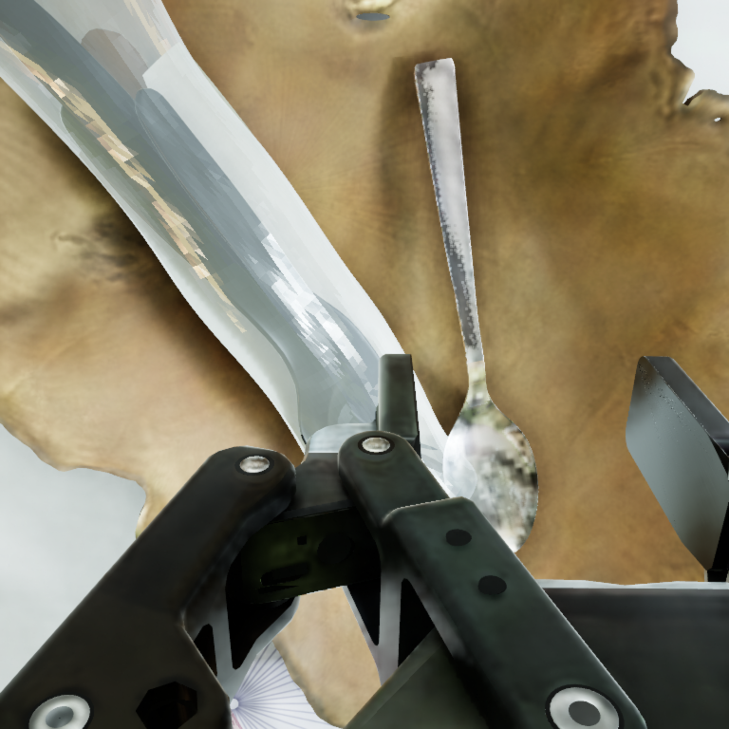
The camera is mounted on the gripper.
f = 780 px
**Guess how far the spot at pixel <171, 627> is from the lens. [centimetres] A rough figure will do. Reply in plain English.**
The distance between the lens and the spot at pixel <171, 627> is 9 cm.

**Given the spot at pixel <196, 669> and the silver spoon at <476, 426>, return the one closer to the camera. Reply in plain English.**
Weighing the spot at pixel <196, 669> against the silver spoon at <476, 426> for camera distance, the nearer is the spot at pixel <196, 669>.

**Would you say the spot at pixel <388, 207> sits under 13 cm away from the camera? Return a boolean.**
false

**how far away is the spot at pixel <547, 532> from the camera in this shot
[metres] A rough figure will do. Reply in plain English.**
The spot at pixel <547, 532> has a depth from the camera of 0.28 m.

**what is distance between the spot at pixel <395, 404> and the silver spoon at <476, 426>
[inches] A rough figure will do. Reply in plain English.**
Taking depth into account, the spot at pixel <395, 404> and the silver spoon at <476, 426> are 6 in apart.

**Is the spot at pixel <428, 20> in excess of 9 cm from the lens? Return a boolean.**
true

